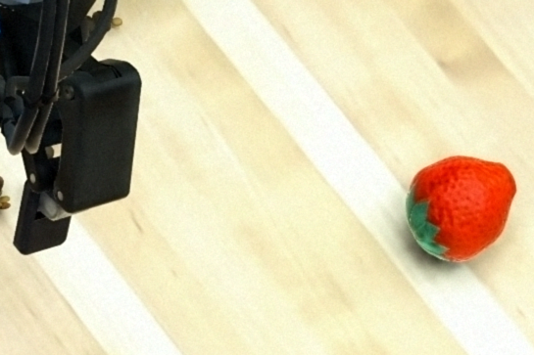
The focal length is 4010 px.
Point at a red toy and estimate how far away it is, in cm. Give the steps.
Position in the image: (455, 209)
Edges: (440, 258), (473, 157)
Span in the image = √((473 − 440)² + (258 − 157)²) = 106 px
Physical span ≈ 4.6 cm
Depth = focal length × physical span ÷ span in the image = 4010 × 4.6 ÷ 106 = 174.0 cm
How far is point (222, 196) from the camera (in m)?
1.749
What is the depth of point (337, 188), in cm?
175.9
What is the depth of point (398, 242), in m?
1.751
